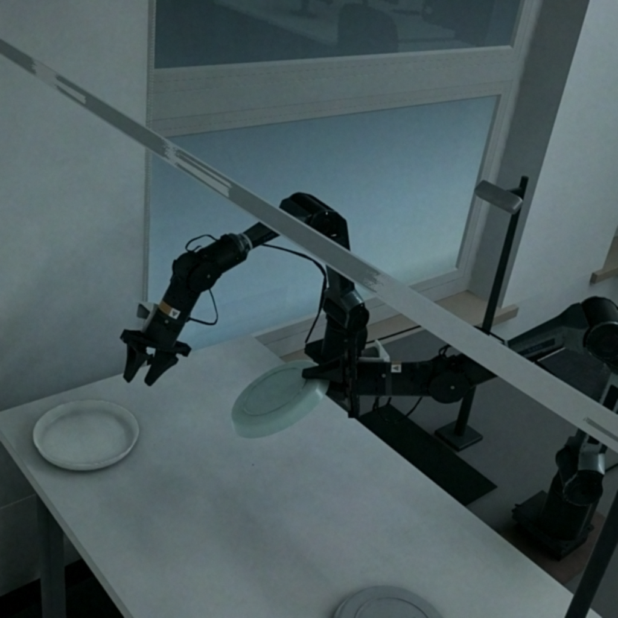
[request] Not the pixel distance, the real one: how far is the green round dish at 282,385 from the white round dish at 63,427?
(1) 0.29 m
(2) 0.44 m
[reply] 2
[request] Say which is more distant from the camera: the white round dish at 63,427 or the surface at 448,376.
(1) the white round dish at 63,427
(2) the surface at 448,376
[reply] 1
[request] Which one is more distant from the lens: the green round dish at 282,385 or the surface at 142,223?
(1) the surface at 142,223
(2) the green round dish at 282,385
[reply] 1
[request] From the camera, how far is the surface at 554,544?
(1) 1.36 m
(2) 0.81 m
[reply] 1
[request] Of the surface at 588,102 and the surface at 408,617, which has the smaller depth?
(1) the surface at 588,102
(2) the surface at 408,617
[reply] 2
